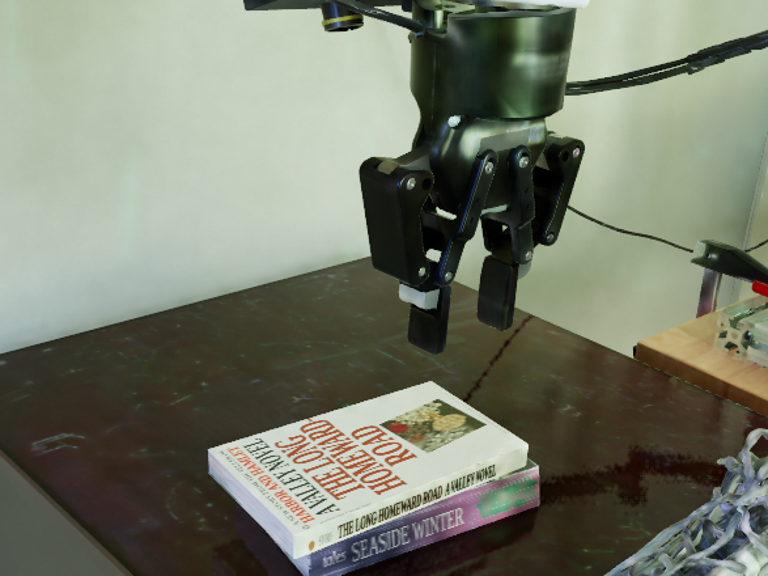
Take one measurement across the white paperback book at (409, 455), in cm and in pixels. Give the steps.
Real span ≈ 18.1 cm
Edges: (242, 507), (502, 427)
Span in the image = √((502 - 242)² + (507 - 427)²) = 272 px
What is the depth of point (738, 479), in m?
0.56
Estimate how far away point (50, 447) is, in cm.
73.4
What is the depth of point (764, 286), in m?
1.01
